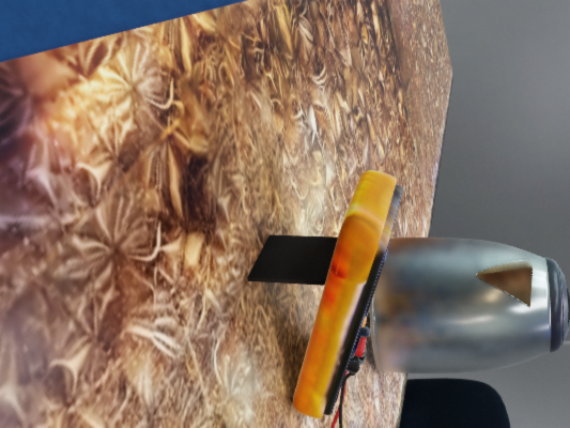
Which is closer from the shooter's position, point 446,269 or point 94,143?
point 94,143

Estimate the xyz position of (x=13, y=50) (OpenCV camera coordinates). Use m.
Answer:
(-0.063, -0.038, 0.157)

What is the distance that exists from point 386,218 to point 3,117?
238mm

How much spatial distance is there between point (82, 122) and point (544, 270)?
51.6 centimetres

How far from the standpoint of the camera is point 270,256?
1.597 feet

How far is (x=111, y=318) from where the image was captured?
326 mm

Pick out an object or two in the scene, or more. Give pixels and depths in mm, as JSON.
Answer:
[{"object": "yellow digital multimeter", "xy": [328, 350], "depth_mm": 461}, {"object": "silver kettle", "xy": [523, 295], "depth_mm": 652}]

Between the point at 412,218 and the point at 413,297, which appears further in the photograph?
the point at 412,218

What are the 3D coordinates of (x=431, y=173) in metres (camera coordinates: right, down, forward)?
(0.277, -0.076, 1.255)

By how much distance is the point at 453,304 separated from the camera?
0.66 m

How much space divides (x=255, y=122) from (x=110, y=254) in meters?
0.21

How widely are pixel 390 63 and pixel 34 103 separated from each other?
2.606ft

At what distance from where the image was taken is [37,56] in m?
0.30

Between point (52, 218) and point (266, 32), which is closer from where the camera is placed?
point (52, 218)

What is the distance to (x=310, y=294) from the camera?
584mm

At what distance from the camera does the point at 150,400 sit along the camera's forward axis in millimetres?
348

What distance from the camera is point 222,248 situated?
0.44m

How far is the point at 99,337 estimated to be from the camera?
31.7cm
